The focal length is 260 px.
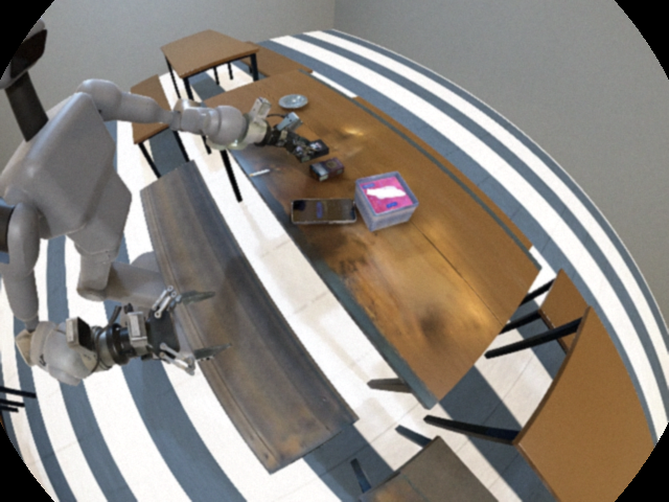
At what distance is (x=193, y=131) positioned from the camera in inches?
21.28

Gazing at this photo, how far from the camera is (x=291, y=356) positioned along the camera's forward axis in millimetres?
813

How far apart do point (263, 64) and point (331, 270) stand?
2.291 m

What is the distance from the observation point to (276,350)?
0.818 m

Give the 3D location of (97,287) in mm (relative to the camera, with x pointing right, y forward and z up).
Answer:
(-920, 702, -140)

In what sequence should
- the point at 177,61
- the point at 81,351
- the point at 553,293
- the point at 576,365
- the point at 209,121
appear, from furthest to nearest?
the point at 177,61 > the point at 553,293 > the point at 576,365 > the point at 209,121 > the point at 81,351

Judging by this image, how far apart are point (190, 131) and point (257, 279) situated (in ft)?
1.887

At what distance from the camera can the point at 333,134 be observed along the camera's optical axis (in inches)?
35.07

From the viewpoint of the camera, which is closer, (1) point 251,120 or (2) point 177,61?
(1) point 251,120

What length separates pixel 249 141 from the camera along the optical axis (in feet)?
1.870

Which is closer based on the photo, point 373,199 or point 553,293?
point 373,199

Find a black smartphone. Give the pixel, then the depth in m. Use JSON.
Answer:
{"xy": [332, 212], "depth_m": 0.701}

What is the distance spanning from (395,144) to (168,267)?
1030 mm

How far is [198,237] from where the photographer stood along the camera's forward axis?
3.303 feet

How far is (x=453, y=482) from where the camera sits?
1.942 ft

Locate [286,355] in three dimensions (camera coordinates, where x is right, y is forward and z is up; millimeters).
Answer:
(-160, 814, -350)

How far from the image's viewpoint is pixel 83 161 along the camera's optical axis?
35.5 cm

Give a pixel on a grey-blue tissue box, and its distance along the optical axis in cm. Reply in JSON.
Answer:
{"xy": [399, 215], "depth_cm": 66.8}

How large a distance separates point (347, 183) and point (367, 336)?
0.450 m
